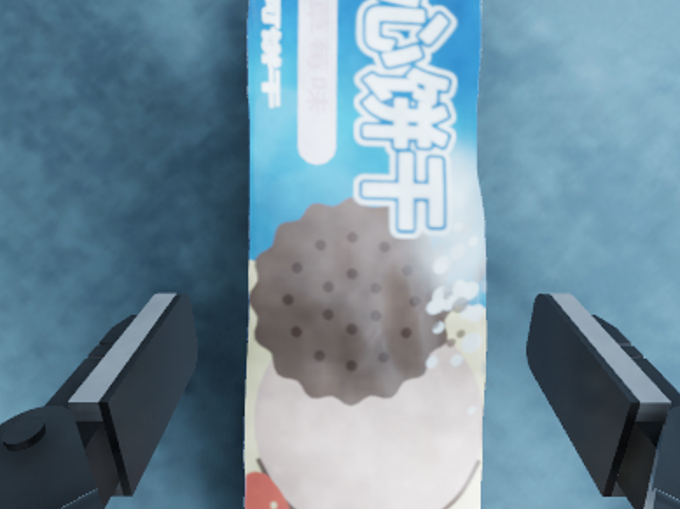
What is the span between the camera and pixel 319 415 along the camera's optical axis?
3.78 inches

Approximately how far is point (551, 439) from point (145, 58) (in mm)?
183

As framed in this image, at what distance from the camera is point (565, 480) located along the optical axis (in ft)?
0.48

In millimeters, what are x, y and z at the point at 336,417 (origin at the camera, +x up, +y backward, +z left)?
(-34, -96, 0)

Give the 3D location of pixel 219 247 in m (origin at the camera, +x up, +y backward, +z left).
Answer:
(0.004, -0.141, 0.039)

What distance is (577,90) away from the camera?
13.4cm

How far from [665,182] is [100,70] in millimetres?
189

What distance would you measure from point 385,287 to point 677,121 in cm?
12.1

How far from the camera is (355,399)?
96 millimetres

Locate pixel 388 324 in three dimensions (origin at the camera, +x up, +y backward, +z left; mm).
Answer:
(-14, -95, -11)

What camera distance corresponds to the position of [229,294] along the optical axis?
0.469 feet

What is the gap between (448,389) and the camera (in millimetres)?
96

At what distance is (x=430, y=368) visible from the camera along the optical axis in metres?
0.10

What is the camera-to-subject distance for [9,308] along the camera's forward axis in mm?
145

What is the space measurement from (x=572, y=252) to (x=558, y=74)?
0.06 m

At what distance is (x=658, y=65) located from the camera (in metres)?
0.13
